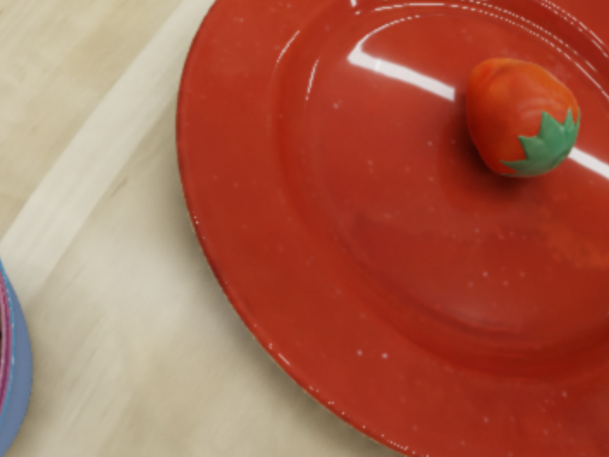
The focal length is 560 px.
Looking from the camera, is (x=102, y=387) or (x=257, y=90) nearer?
(x=102, y=387)

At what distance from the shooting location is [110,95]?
0.224 meters

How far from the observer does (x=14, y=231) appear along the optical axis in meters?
0.197

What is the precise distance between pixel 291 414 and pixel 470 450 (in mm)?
62

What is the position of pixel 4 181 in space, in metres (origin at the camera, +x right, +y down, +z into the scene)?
(-0.121, -0.021, 0.204)

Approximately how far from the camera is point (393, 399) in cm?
16.8

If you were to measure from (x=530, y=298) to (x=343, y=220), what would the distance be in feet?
0.261

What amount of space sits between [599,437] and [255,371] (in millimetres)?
126

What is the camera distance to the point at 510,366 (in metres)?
0.188

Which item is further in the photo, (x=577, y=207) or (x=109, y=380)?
(x=577, y=207)

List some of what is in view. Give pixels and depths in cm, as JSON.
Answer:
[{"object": "red toy", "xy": [525, 97], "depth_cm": 18.6}, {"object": "red plate", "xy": [389, 222], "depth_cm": 21.0}]

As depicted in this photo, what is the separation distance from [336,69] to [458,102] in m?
0.054

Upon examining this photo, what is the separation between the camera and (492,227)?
214 millimetres

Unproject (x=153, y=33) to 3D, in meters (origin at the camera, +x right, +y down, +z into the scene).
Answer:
(-0.066, -0.090, 0.239)

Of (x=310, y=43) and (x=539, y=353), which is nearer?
(x=539, y=353)

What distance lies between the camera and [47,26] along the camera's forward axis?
0.774 ft

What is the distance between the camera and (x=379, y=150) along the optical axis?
0.221 meters

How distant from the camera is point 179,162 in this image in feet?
0.608
